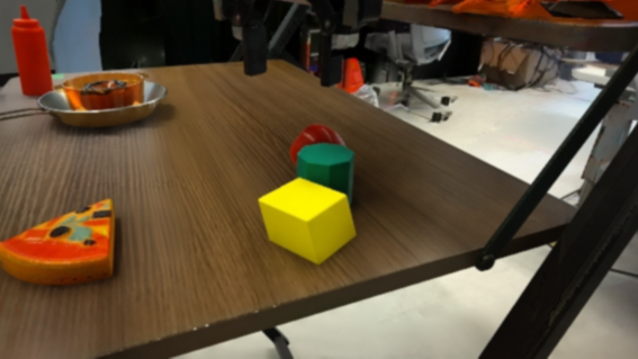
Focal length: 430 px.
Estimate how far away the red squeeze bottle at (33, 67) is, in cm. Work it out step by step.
Real size ≈ 8.6 cm
Edges: (27, 27), (38, 95)
Apparent size = √((38 − 27)² + (95 − 27)²) = 69 px
Distance = focal length × real size / apparent size = 430 × 8.6 / 69 = 53.6 cm
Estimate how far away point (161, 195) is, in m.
0.33
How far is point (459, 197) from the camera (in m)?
0.33
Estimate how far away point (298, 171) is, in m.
0.30
